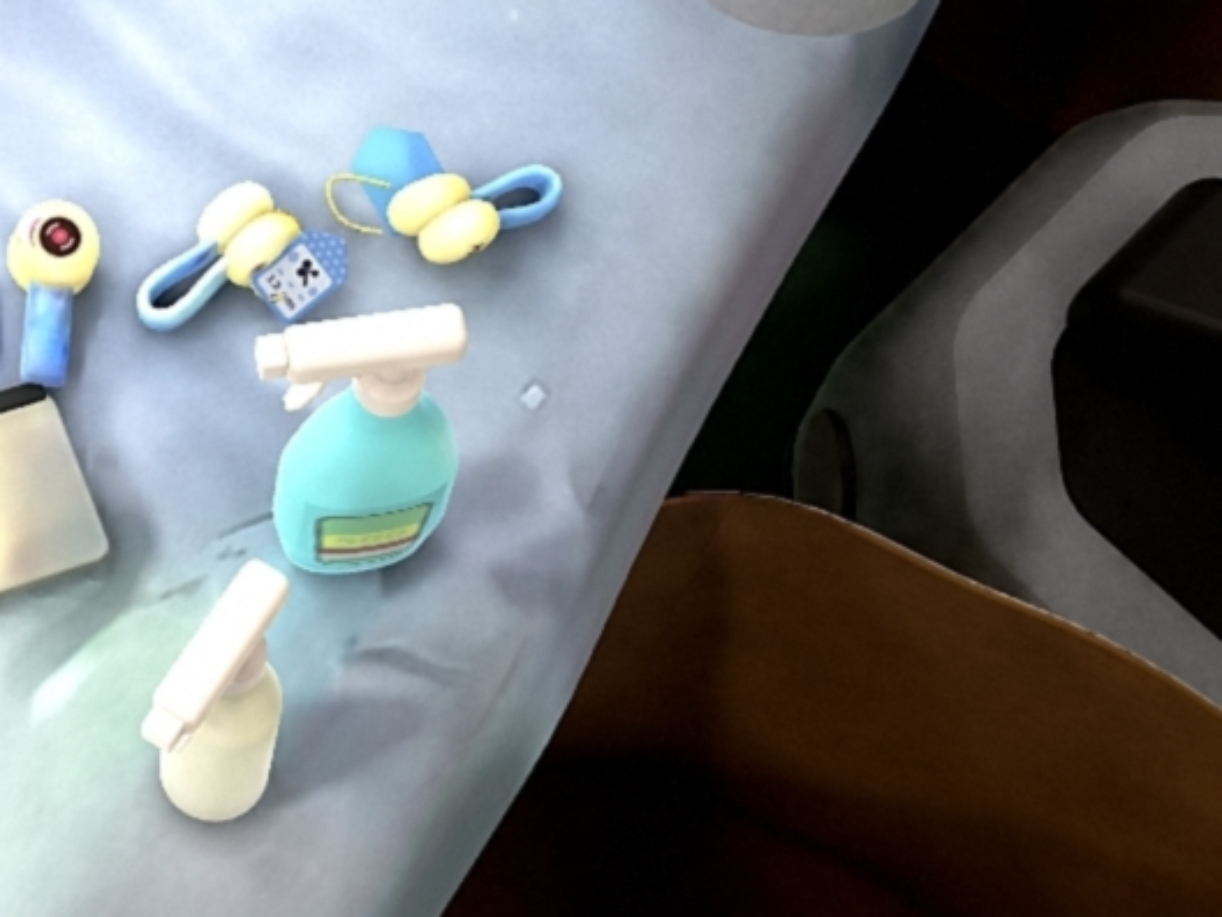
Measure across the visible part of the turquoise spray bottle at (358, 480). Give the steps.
Physical size ≈ 8.1 cm
Endpoints: (278, 473), (451, 489)
Apparent size = √((451 - 278)² + (489 - 473)²) = 174 px
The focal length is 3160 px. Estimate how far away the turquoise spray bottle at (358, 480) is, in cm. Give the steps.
Distance = focal length · physical size / apparent size = 3160 · 8.1 / 174 = 147.1 cm
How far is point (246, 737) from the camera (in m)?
1.39
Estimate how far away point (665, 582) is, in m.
1.88
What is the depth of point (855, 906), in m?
2.23
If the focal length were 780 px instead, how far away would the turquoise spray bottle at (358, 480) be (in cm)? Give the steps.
Distance = focal length · physical size / apparent size = 780 · 8.1 / 174 = 36.3 cm
